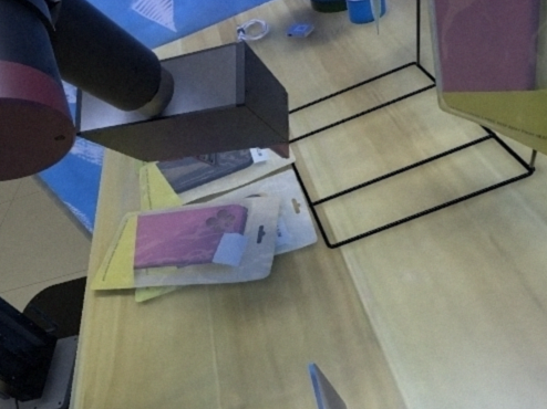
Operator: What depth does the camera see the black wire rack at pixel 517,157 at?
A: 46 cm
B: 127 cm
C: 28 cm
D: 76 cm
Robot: A
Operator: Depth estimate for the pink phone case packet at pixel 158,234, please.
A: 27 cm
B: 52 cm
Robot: B
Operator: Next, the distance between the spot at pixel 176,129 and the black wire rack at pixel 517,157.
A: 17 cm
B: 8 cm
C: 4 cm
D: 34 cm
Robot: D
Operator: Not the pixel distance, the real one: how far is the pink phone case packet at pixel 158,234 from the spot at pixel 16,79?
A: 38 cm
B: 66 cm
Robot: A
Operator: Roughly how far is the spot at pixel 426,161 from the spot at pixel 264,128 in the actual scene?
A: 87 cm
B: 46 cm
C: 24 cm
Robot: C
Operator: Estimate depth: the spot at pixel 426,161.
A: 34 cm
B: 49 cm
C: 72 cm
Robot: B
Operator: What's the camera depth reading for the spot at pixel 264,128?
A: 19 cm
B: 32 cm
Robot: B
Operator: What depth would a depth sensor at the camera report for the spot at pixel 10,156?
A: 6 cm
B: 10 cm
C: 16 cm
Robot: C
